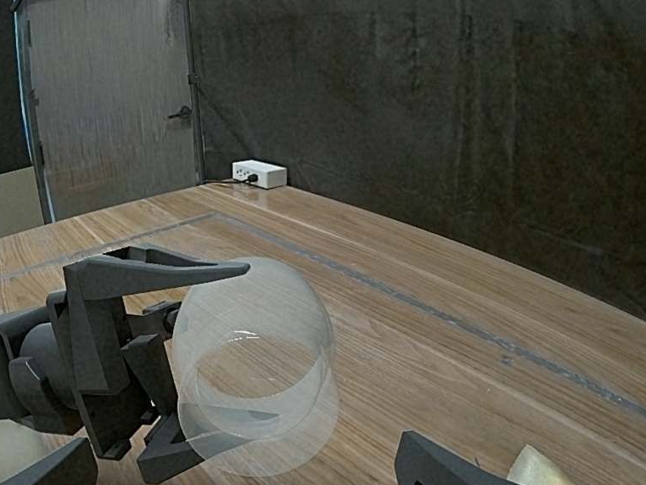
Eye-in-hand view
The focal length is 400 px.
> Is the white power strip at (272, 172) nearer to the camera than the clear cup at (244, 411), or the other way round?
the clear cup
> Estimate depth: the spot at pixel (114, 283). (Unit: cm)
about 16.5 centimetres
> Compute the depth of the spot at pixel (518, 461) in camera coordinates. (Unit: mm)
about 281 millimetres
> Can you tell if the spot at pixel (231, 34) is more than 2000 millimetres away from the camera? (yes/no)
no
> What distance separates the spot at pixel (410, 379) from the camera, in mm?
about 401 millimetres
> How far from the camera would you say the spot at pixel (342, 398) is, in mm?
about 368 millimetres
